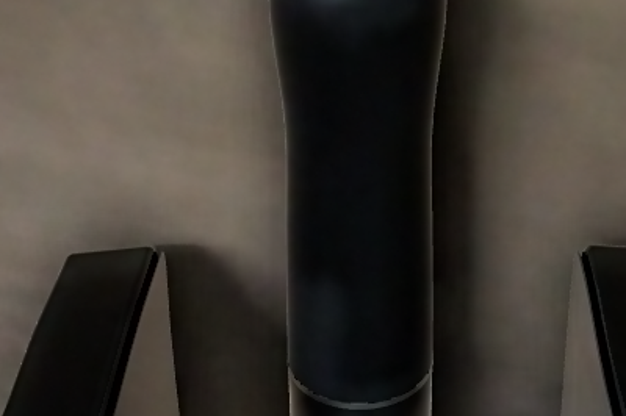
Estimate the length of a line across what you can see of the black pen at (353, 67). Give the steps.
Physical size ≈ 1.1 cm
Edges: (277, 67), (439, 67)
Size in pixels = 439 − 277 = 162 px
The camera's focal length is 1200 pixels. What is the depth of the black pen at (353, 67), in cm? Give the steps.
Depth = focal length × physical size / size in pixels = 1200 × 1.1 / 162 = 8.1 cm
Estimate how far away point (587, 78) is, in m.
0.09
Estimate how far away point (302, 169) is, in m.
0.08
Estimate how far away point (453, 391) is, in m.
0.10
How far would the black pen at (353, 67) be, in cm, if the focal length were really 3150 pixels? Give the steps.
Depth = focal length × physical size / size in pixels = 3150 × 1.1 / 162 = 21.4 cm
